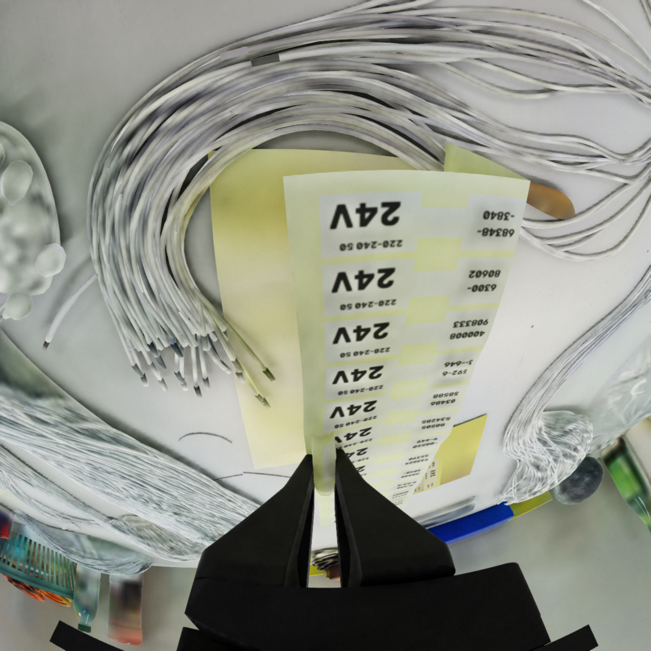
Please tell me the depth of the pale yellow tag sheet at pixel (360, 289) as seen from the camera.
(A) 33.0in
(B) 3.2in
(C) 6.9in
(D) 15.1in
(B) 3.2in
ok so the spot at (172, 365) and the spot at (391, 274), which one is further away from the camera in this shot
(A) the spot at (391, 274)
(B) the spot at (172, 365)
(B) the spot at (172, 365)
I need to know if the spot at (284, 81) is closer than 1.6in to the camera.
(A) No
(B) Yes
(A) No
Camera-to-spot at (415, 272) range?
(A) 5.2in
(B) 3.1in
(B) 3.1in
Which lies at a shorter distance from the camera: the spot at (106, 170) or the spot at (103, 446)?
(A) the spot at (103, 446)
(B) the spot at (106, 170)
(B) the spot at (106, 170)
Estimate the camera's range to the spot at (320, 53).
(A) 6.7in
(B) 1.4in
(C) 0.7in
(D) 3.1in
(D) 3.1in
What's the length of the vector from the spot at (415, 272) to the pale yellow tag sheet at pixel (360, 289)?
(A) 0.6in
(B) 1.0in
(A) 0.6in
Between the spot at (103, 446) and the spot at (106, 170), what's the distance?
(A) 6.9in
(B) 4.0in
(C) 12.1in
(A) 6.9in
